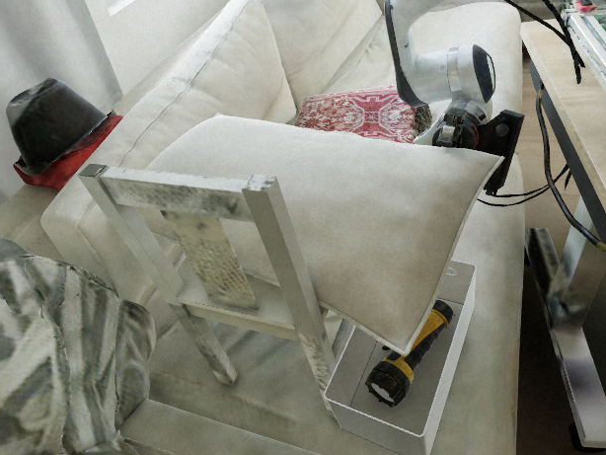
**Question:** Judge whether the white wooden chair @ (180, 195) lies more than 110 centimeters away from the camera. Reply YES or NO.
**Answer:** NO

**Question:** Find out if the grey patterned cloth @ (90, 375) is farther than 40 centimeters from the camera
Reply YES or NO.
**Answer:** YES

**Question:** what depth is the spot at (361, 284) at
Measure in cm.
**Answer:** about 60.3 centimeters

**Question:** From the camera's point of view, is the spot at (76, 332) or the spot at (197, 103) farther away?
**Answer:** the spot at (197, 103)

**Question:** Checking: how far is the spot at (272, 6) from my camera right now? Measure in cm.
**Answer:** about 149.5 centimeters

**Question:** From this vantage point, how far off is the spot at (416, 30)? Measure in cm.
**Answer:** about 191.5 centimeters

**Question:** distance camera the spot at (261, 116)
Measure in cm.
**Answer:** about 127.5 centimeters

